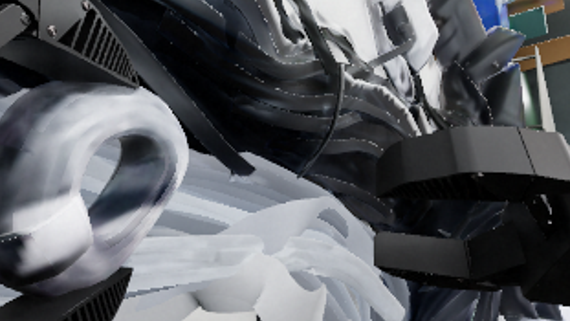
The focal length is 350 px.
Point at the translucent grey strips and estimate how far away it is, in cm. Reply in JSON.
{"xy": [176, 257], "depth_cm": 29.5}
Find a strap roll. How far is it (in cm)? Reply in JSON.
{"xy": [39, 217], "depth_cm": 11.8}
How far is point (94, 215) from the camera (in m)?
0.160
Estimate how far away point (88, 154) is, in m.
0.133
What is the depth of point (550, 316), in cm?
133.4
